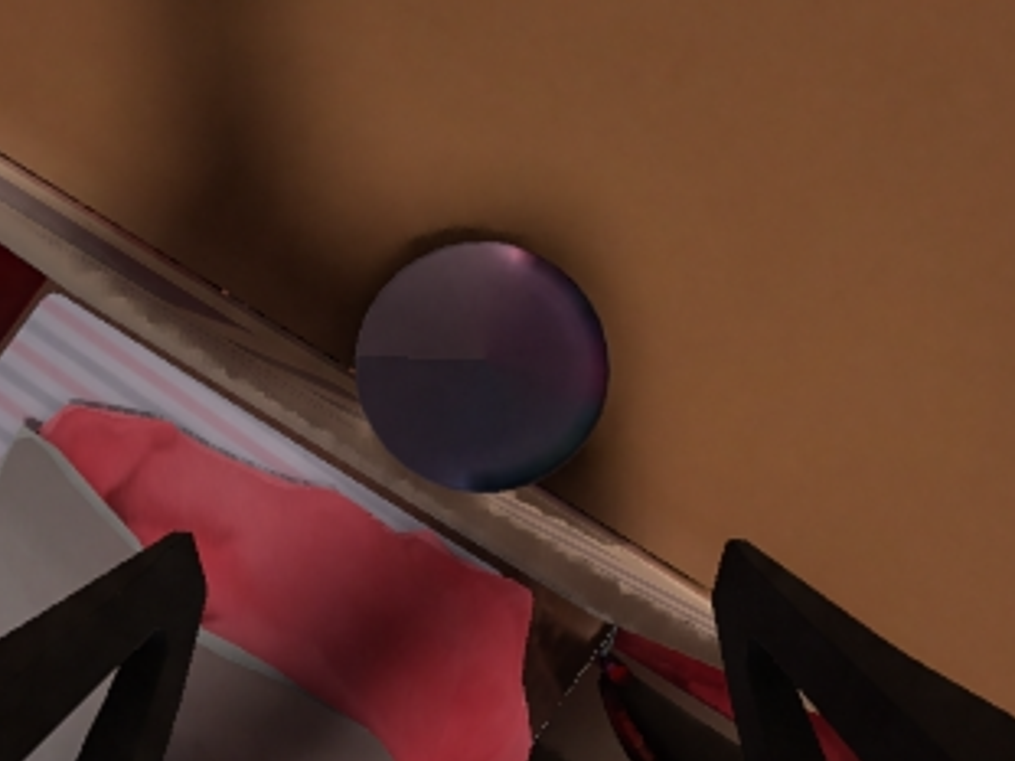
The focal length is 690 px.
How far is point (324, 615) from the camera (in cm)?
60.7
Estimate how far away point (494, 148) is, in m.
0.167
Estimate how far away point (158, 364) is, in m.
0.649
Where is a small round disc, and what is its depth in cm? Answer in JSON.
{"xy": [497, 347], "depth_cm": 14.6}
